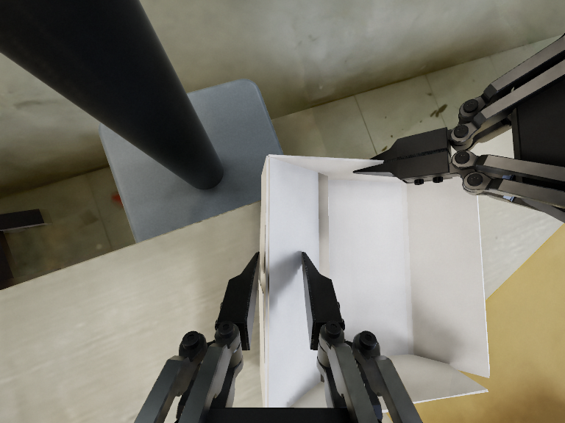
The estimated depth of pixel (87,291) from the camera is 17.3 centimetres.
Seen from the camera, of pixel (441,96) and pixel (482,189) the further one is pixel (441,96).
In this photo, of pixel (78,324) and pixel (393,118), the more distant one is pixel (393,118).
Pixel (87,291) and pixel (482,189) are 26.6 centimetres apart.
